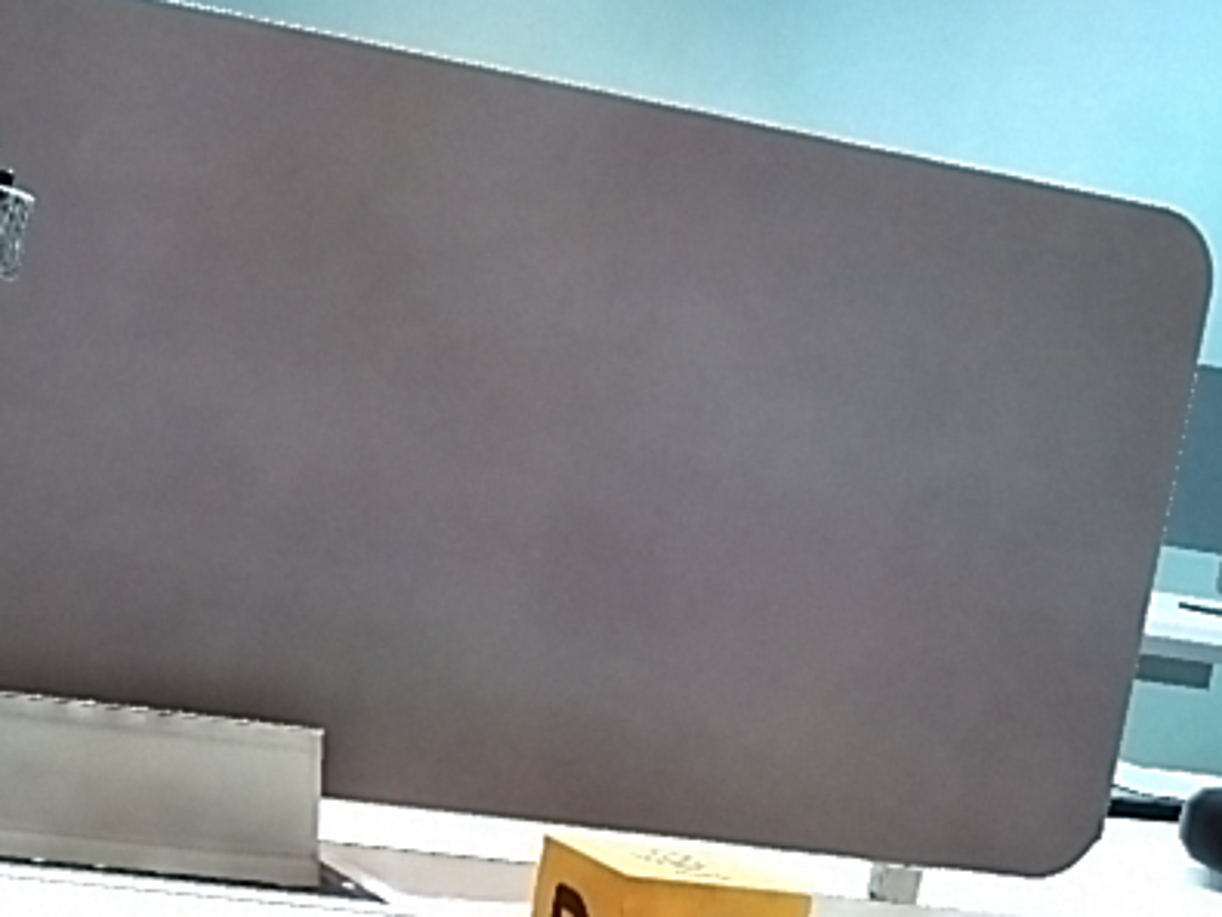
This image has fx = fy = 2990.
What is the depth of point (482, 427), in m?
1.306
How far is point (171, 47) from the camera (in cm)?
123.6
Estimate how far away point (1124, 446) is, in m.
1.410
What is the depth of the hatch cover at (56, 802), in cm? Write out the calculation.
Actual size ≈ 6.8 cm
Edges: (51, 860), (67, 698)
Size in the image = sqrt((67 - 51)^2 + (860 - 698)^2) = 163 px
Depth = focal length * actual size / size in the image = 2990 * 6.8 / 163 = 124.7 cm
